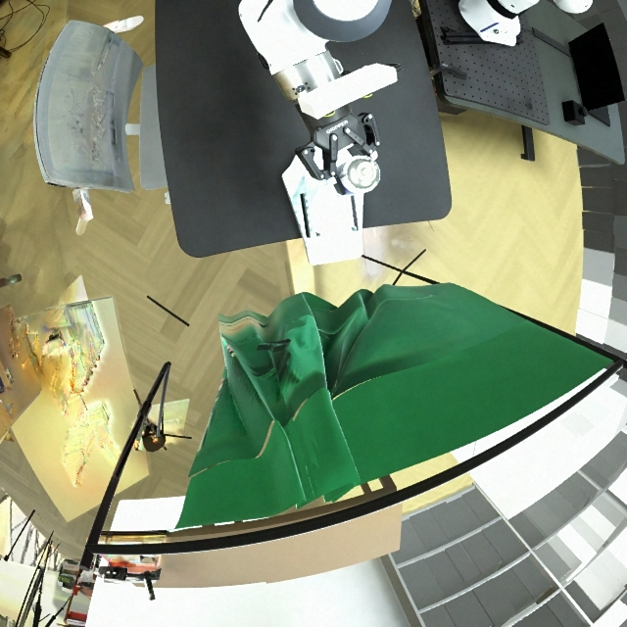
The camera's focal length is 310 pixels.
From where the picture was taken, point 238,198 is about 639 millimetres away.
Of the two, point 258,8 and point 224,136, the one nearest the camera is point 258,8.
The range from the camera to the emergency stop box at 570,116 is 690 millimetres.
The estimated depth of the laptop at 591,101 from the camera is 668 millimetres.
